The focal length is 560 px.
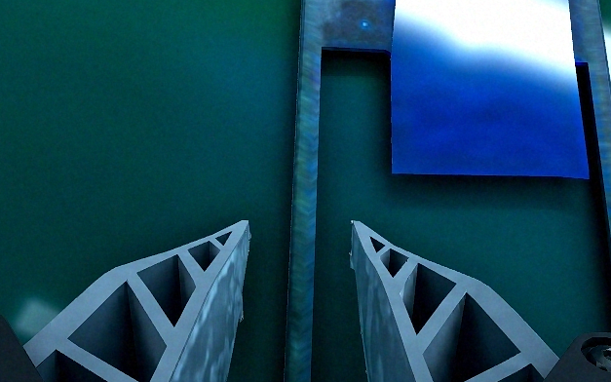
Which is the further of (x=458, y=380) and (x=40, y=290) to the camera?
(x=40, y=290)

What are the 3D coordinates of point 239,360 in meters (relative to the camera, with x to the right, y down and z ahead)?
(-0.014, 0.037, 0.122)

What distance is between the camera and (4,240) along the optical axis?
0.129m

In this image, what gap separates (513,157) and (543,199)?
0.014 m

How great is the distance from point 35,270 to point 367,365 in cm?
8.0

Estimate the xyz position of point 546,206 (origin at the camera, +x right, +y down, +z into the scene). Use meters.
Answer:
(0.057, 0.004, 0.133)

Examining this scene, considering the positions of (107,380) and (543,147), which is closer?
(107,380)

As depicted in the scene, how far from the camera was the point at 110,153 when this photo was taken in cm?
13.6

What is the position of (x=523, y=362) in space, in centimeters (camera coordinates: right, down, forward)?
(2.6, 2.0, 6.6)

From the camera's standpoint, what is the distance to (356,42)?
0.139 meters

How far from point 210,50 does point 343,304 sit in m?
0.073

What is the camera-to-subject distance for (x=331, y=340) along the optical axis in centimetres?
12.3

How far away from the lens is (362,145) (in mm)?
137

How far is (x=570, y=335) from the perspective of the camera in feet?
0.408

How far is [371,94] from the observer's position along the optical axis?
142mm

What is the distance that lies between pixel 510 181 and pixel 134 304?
94mm

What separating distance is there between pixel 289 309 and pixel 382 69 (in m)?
0.065

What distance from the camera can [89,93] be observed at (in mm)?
141

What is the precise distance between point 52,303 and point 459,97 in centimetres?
10.4

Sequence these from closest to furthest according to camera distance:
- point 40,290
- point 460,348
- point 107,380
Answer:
point 107,380
point 460,348
point 40,290

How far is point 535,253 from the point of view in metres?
0.130

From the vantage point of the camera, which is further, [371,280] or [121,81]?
[121,81]

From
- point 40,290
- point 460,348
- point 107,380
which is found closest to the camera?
point 107,380
